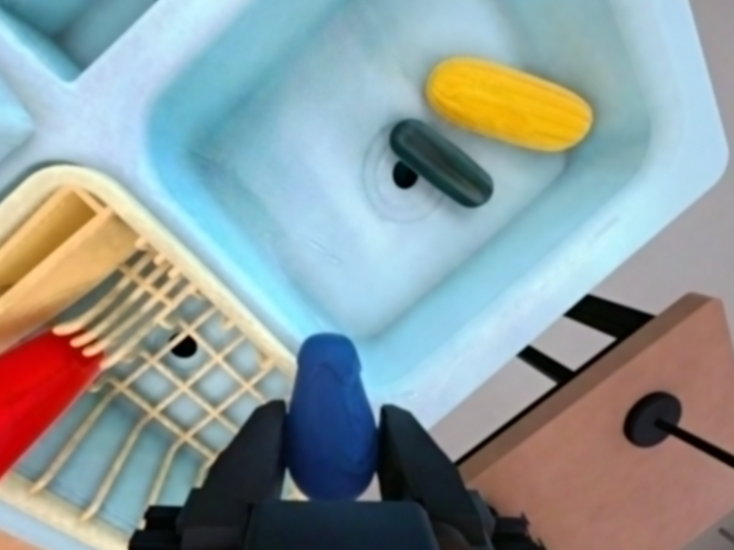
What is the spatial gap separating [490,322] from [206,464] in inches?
7.78

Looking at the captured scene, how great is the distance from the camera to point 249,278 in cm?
13.1

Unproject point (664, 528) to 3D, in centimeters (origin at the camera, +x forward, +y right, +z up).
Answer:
(49.7, 40.1, -34.9)

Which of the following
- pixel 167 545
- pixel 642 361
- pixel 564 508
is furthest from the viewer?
pixel 564 508

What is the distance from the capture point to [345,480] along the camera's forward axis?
0.100 metres

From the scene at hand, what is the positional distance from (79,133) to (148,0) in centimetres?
7.2

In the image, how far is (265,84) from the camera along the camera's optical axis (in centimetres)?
15.1

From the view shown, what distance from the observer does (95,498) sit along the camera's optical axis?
0.424 ft

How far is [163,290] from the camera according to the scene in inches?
5.64

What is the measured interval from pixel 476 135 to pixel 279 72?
12.3cm

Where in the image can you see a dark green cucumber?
(440, 173)

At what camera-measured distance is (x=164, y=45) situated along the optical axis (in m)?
0.096

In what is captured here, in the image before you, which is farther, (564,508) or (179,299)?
(564,508)

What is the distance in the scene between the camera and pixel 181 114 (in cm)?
12.2

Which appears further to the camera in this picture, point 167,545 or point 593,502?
point 593,502

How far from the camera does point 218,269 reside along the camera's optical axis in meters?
0.121

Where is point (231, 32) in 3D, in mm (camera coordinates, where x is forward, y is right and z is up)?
(108, -52, 92)

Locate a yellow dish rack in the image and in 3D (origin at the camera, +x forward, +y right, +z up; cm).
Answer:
(68,242), at (9.6, -10.6, 1.2)

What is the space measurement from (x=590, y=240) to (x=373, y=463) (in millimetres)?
157
